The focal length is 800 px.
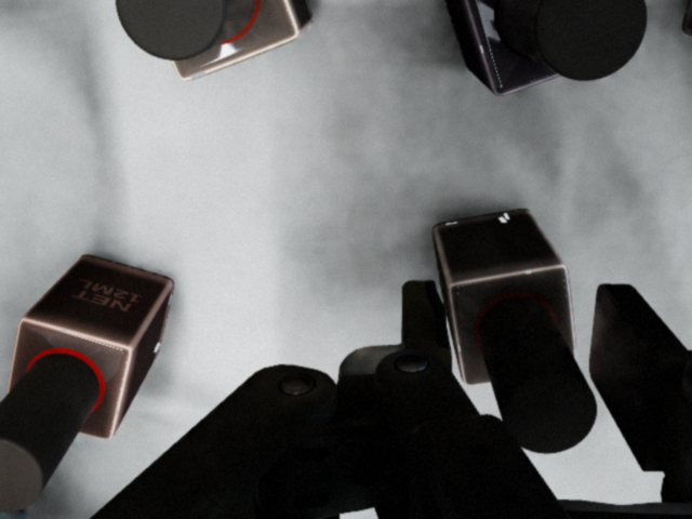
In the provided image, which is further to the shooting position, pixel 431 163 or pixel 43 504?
pixel 43 504

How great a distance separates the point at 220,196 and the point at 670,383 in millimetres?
127

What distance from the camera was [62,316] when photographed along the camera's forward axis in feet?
0.603

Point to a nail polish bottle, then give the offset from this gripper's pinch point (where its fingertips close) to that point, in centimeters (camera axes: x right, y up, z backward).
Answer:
(115, 300), offset (-9.3, 0.3, -2.8)

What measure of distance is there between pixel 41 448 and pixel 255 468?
6.8 cm

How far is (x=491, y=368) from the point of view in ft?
0.513

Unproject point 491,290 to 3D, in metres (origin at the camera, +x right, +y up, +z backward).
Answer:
(0.032, -0.007, -0.173)

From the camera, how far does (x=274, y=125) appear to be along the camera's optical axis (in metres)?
0.208

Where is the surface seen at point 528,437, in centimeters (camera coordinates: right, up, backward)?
(3.3, -3.2, -14.4)

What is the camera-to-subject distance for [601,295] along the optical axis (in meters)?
0.163

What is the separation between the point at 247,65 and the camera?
202mm

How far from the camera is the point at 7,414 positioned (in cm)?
15.5

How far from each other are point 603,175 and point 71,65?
14.0 centimetres

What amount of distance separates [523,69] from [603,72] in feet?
0.120

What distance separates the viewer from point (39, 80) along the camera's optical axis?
0.677ft

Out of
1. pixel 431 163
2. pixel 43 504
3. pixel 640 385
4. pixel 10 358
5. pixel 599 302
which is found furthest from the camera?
pixel 43 504

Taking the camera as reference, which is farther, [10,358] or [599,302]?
[10,358]

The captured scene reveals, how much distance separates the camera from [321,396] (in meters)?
0.115
